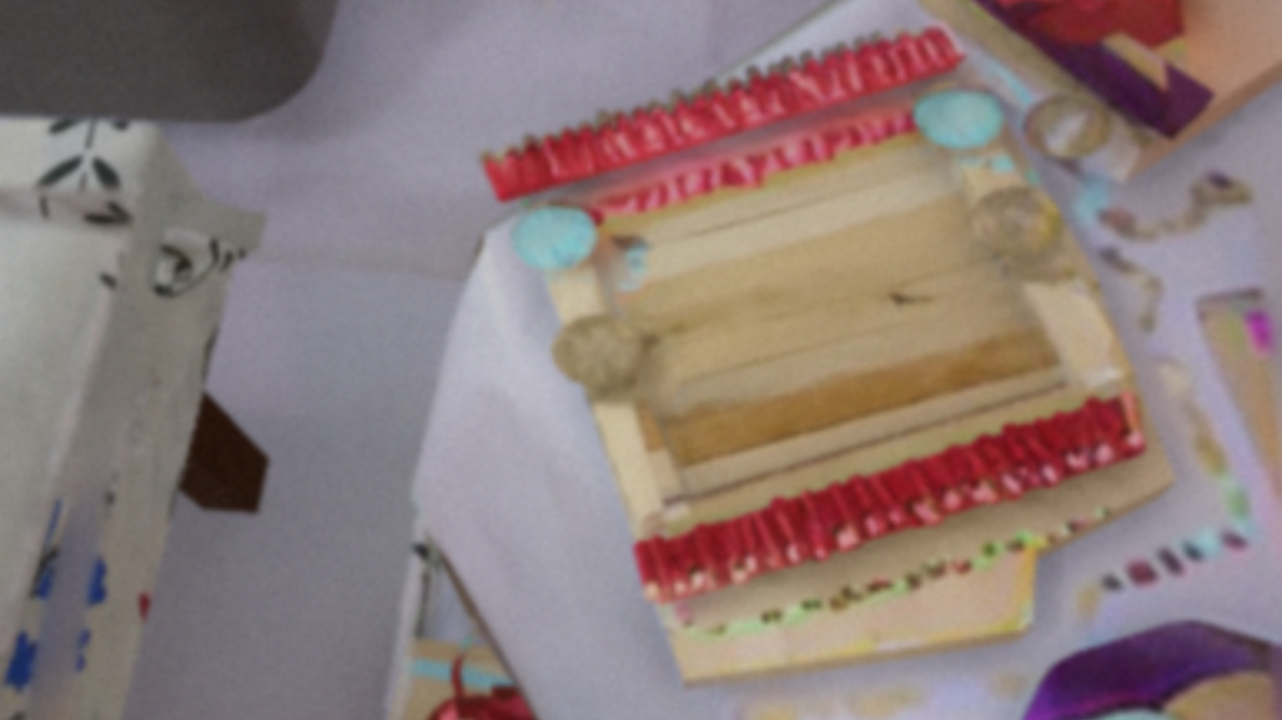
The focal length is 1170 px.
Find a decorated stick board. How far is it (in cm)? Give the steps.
Pixel: (924, 356)
Endpoints: (731, 76), (954, 649)
Span in the image = √((954 − 731)² + (649 − 76)²) = 615 px
Physical span ≈ 14.8 cm
Depth = focal length × physical span ÷ span in the image = 1170 × 14.8 ÷ 615 = 28.2 cm
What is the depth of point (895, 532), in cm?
25.0
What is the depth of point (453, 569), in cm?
35.1
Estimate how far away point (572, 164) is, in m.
0.292
